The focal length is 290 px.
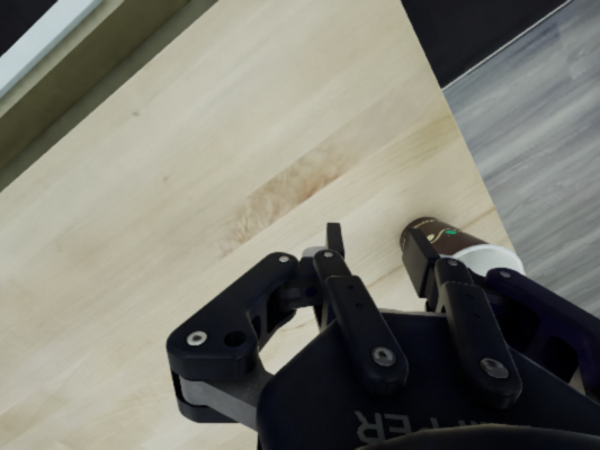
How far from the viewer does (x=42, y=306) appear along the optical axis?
0.36m

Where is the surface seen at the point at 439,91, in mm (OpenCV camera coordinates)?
(143, -136, 293)

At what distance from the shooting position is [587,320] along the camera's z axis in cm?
8.8

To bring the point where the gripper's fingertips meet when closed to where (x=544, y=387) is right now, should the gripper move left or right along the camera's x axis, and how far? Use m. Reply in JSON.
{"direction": "right", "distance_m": 0.018}

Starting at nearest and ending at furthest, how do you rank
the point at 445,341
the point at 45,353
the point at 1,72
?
1. the point at 445,341
2. the point at 1,72
3. the point at 45,353

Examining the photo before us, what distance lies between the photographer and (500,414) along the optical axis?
62 millimetres

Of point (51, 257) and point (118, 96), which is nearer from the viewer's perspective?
point (118, 96)

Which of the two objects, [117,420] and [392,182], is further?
[117,420]

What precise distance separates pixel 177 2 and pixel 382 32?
0.27 metres

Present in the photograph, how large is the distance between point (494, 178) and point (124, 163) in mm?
1405

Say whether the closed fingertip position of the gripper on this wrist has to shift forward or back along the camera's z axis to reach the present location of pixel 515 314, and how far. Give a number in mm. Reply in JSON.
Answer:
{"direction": "back", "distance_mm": 52}

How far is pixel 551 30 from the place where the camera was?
3.418ft

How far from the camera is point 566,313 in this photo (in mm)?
91

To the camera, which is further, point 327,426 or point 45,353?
point 45,353

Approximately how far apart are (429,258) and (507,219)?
1.51 m

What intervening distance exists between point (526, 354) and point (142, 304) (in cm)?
38.9

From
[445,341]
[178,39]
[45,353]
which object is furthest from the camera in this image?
[45,353]

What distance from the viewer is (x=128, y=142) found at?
0.30 meters

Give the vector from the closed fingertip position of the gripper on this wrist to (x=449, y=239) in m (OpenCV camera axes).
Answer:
(0.101, 0.005, 0.105)

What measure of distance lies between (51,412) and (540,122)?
1683mm

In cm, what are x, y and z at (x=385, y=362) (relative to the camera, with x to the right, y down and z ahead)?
(2.0, 3.2, 6.6)

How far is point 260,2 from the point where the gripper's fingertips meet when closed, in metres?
0.24

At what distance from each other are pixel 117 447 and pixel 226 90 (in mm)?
552

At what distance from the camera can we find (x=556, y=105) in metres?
1.14

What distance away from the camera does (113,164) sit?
1.004 feet

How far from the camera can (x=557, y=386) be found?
0.226 feet

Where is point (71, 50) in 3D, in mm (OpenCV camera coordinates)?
(-240, -184, 317)
